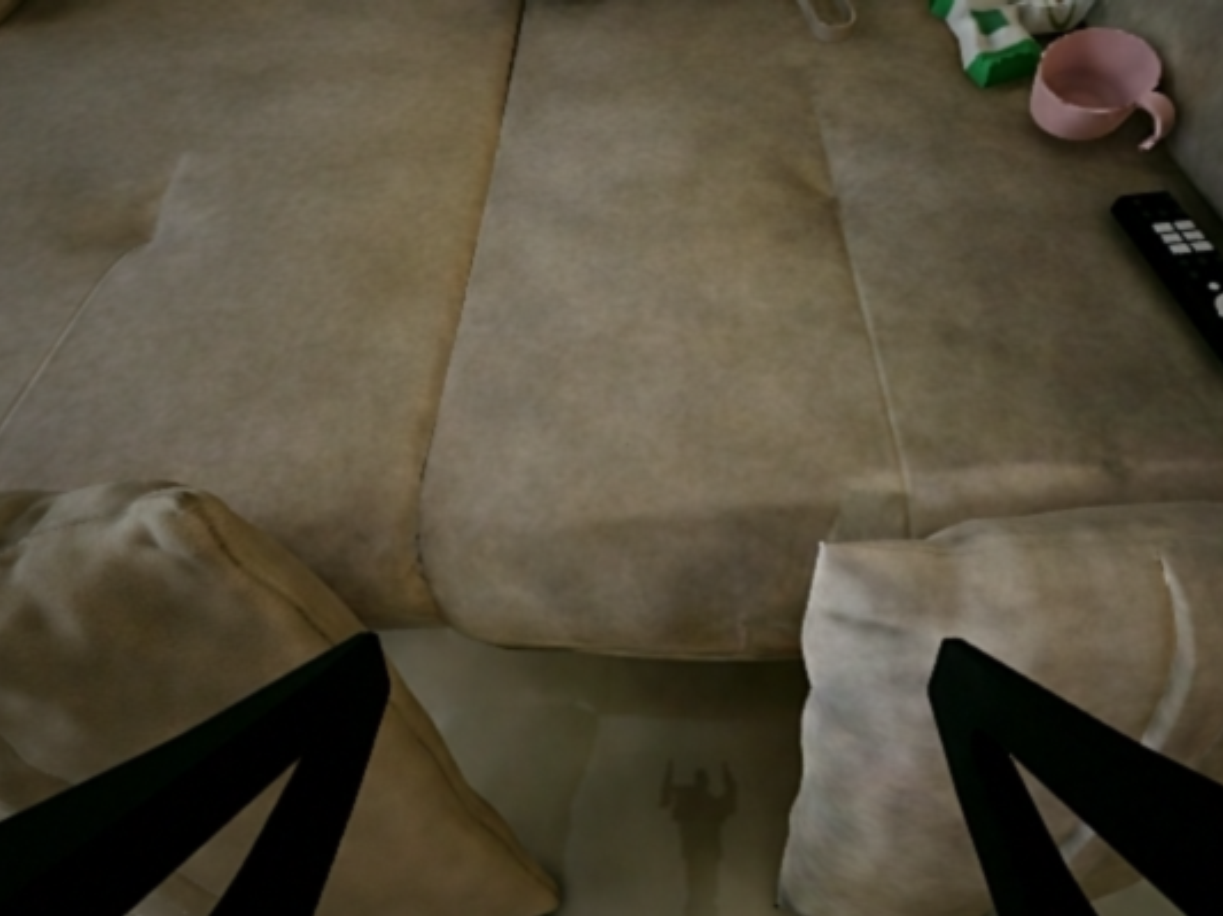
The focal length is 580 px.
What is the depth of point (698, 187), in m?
0.471
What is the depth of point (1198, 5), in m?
0.429
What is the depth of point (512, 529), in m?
0.334
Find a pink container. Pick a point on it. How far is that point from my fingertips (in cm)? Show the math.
Where the fingertips would meet: at (663, 661), depth ≈ 10.6 cm
Pink container: at (1088, 81), depth ≈ 48.5 cm
Forward = object depth - fingertip depth = 48.5 - 10.6 = 37.9 cm
Right of the fingertips ≈ 34.5 cm
Down from the fingertips ≈ -35.0 cm
Total distance = √(forward² + right² + down²) = √(37.9² + 34.5² + (-35.0)²) = 62.1 cm
